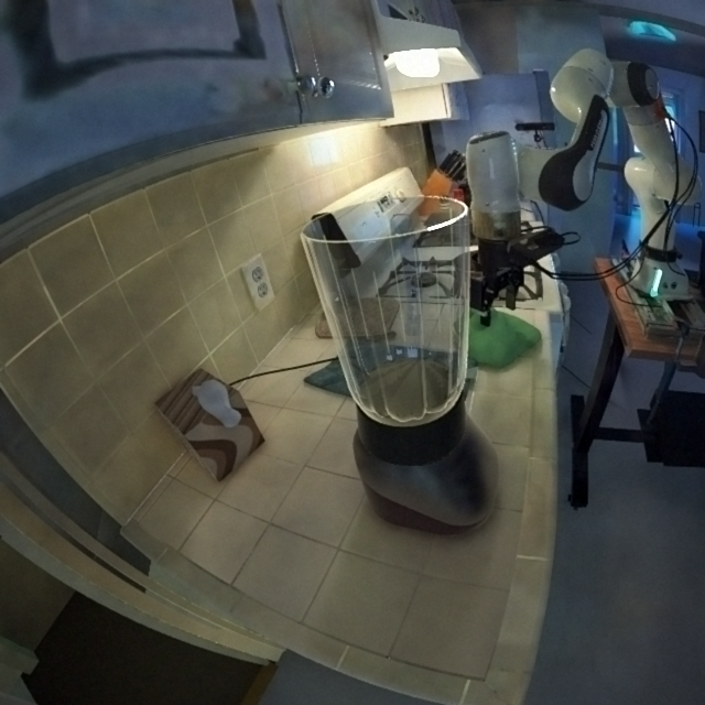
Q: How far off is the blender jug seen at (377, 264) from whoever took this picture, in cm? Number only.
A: 21.8
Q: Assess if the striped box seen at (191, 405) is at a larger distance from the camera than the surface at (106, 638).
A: No
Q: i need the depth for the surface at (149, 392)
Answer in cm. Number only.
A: 52.3
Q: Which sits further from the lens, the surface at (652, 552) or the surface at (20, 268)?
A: surface at (652, 552)
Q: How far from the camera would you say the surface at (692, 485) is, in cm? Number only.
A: 98.8
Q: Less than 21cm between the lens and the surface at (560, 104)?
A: No
